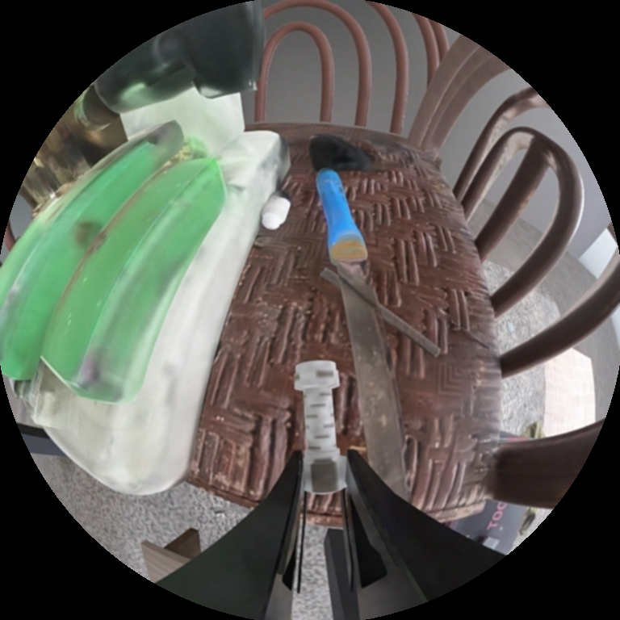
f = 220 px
| the thin grey metal strip near (408, 333) depth value | 0.112 meters |
| the small white cap near (273, 207) depth from viewpoint | 0.141 meters |
| the small white cap near (273, 207) / the thin grey metal strip near (408, 333) distance | 0.121 meters |
